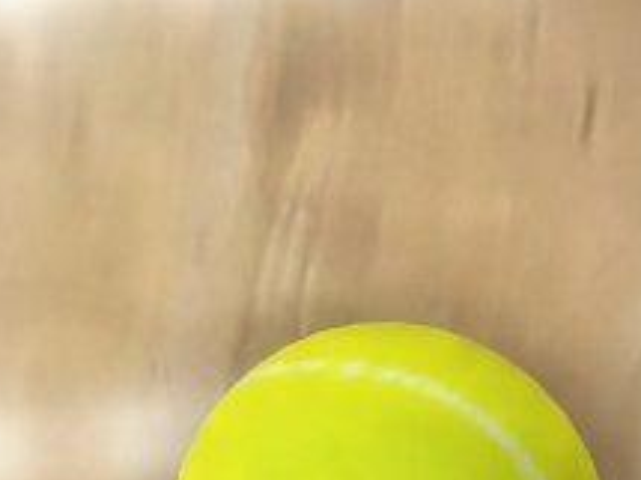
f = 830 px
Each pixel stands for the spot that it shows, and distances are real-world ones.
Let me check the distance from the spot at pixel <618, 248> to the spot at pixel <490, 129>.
approximately 3.1 centimeters
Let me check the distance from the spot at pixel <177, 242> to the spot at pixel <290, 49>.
approximately 4.0 centimeters
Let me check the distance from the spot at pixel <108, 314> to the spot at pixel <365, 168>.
approximately 5.3 centimeters
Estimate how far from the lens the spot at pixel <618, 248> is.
approximately 14.8 centimeters
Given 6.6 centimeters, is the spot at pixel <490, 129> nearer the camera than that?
nope
